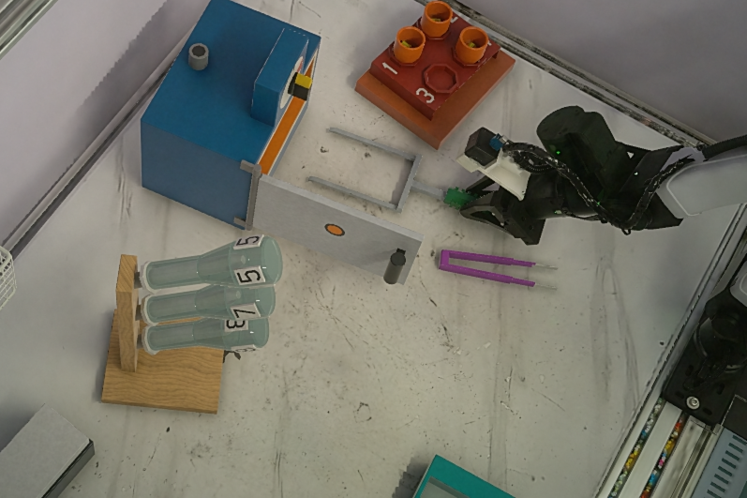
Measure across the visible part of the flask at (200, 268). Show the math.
Actual size ≈ 13.4 cm
Opposite edges: (146, 275), (282, 258)
Size in the image = √((282 - 146)² + (275 - 258)²) = 137 px
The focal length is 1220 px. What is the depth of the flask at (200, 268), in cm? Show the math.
Depth = focal length · actual size / size in the image = 1220 · 13.4 / 137 = 119.3 cm
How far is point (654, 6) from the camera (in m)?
1.523
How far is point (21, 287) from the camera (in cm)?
142.6
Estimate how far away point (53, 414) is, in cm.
129.8
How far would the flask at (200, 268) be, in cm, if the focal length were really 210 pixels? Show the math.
Depth = focal length · actual size / size in the image = 210 · 13.4 / 137 = 20.5 cm
